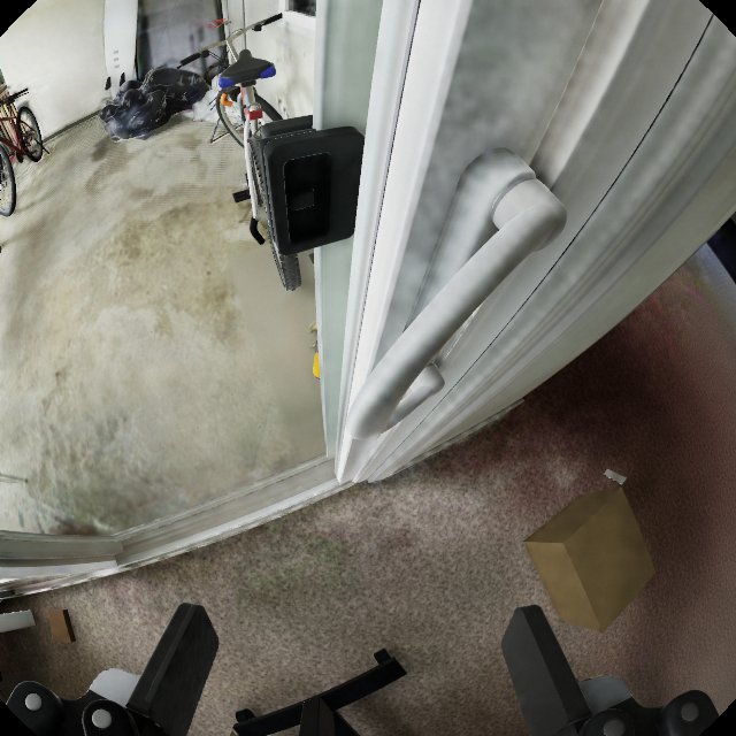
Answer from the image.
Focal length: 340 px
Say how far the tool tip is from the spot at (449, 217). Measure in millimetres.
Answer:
133 mm away.
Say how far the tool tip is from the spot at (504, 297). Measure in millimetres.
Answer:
157 mm away.
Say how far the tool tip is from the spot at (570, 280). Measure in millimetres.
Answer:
176 mm away.
